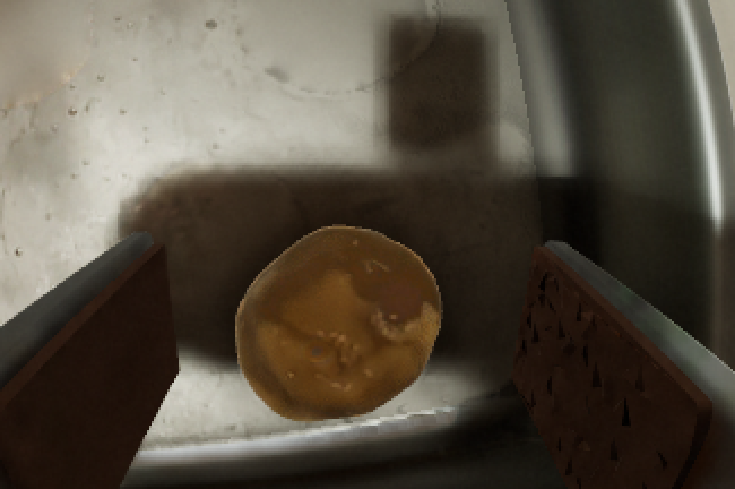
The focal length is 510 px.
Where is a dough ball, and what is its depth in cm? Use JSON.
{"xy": [326, 333], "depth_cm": 9.8}
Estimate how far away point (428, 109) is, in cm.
12.4
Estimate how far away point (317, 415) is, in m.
0.107
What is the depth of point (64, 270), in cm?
12.3
